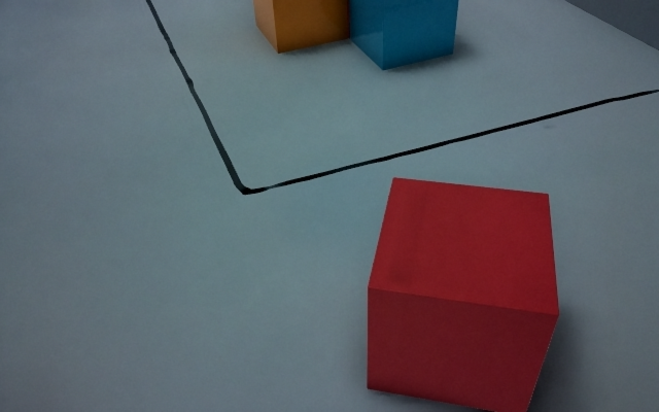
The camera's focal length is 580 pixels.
real distance the spot at pixel 512,116 to the red block seen at 491,293	0.144 m
3D dist the spot at pixel 513,39 to the spot at pixel 469,167	0.118 m
range delta the spot at pixel 219,93 minus the spot at pixel 540,186	0.062 m
the red block seen at 491,293 depth from viewpoint	0.124 m
